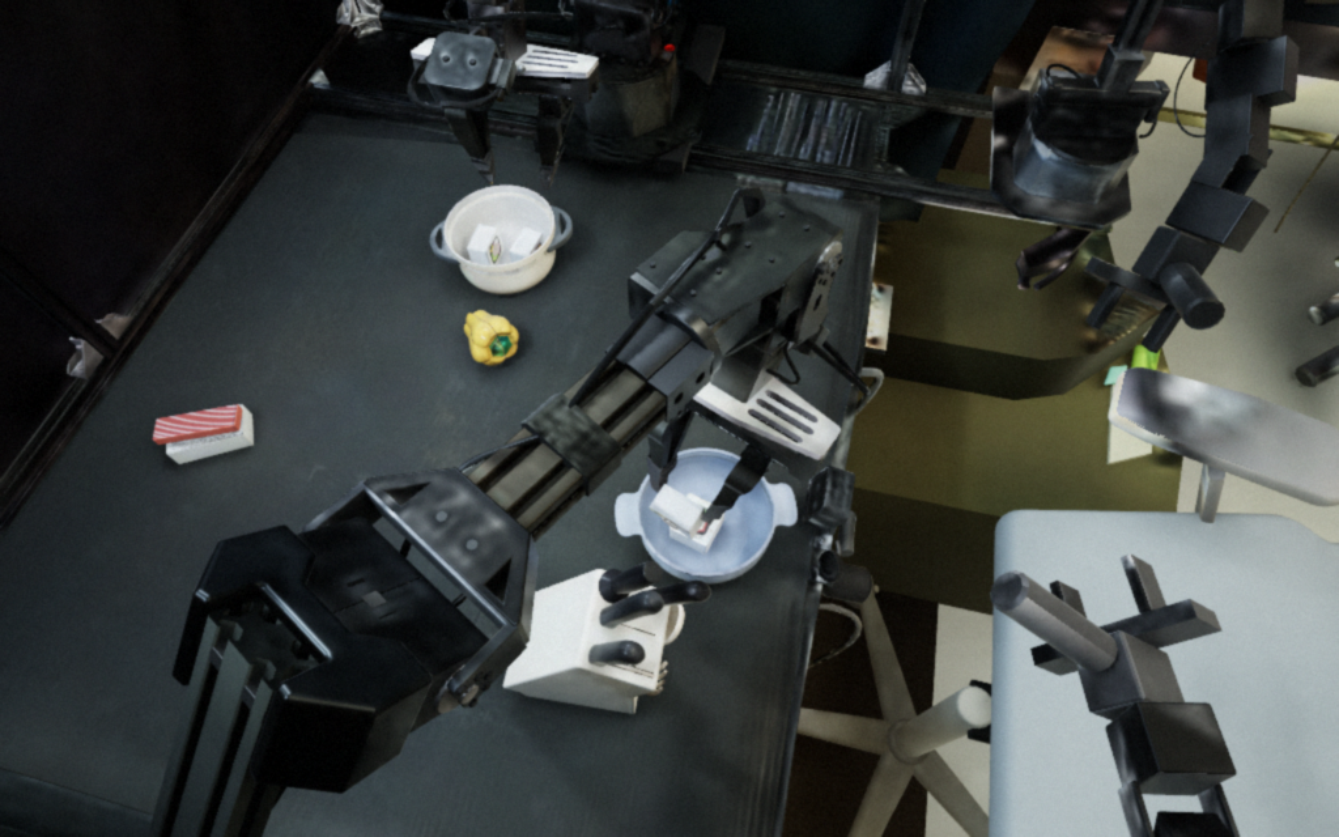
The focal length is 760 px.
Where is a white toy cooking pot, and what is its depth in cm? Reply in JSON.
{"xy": [522, 211], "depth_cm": 86.4}
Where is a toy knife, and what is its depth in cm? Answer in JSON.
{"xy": [603, 654], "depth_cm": 48.5}
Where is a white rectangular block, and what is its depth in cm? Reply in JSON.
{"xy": [692, 513], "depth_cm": 57.6}
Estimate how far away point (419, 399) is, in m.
0.769
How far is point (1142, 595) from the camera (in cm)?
44.4
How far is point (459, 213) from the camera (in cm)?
83.1
